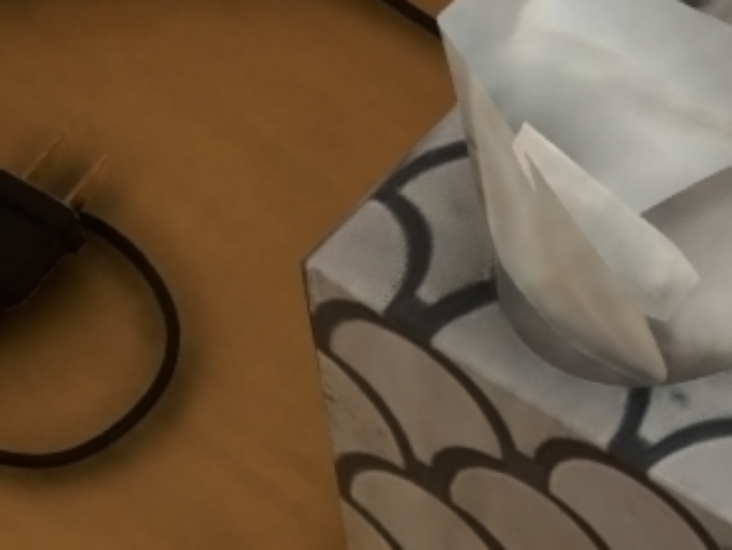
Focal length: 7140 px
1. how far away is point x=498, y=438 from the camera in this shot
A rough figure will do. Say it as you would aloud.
one hundred forty-two centimetres
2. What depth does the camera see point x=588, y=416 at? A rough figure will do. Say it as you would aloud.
one hundred thirty-nine centimetres
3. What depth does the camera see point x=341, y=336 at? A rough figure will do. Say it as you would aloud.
one hundred forty-three centimetres
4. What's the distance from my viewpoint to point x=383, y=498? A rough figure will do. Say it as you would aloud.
one hundred forty-seven centimetres
